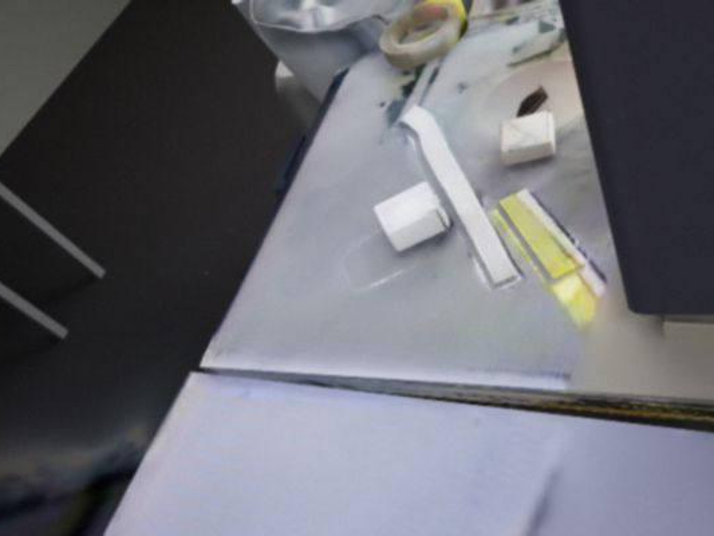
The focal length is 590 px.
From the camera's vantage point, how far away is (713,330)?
376mm

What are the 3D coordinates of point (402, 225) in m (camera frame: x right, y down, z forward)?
(0.041, -0.038, 0.537)

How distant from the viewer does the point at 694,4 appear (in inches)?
8.84

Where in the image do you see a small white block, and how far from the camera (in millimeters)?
(529, 141), 548 millimeters

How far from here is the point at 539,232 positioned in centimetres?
49.7

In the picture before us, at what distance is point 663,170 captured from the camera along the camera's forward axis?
0.289 m

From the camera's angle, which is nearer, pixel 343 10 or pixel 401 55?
pixel 401 55

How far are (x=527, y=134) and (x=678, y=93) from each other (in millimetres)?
305

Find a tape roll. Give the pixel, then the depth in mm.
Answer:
(449, 8), 761 mm

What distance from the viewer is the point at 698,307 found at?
1.196 ft

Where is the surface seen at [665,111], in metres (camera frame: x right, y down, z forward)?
(0.134, -0.068, 0.264)

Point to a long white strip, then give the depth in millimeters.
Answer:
(430, 140), 637 millimeters

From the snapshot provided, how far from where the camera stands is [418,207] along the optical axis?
0.542m

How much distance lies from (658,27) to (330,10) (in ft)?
2.072

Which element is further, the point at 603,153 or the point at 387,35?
the point at 387,35

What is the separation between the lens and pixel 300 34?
0.793 m

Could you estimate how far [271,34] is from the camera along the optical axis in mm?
797

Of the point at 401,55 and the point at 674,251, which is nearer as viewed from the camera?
the point at 674,251

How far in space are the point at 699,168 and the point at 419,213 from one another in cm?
27.4
